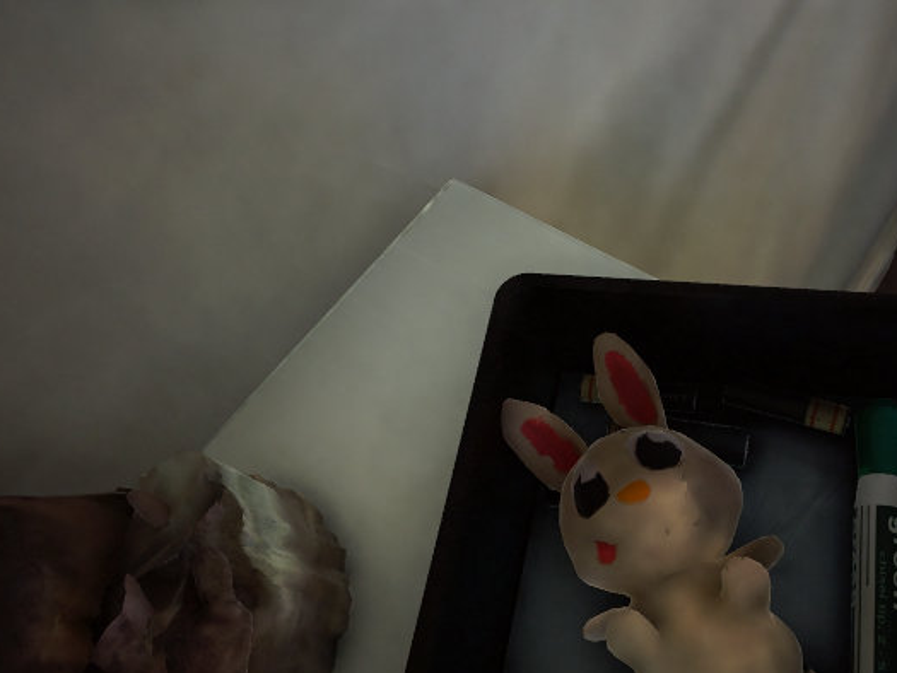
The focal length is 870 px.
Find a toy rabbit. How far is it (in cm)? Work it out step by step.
Position in the image: (670, 520)
Edge pixels: (589, 584), (739, 482)
Size in the image = √((739 − 589)² + (584 − 482)²) = 181 px
Real size ≈ 5.6 cm
Depth = focal length × real size ÷ size in the image = 870 × 5.6 ÷ 181 = 26.9 cm
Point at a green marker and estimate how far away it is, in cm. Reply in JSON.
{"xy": [880, 554], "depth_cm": 27.1}
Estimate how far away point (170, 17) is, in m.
0.261
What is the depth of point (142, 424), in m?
0.334
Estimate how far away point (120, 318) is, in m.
0.301
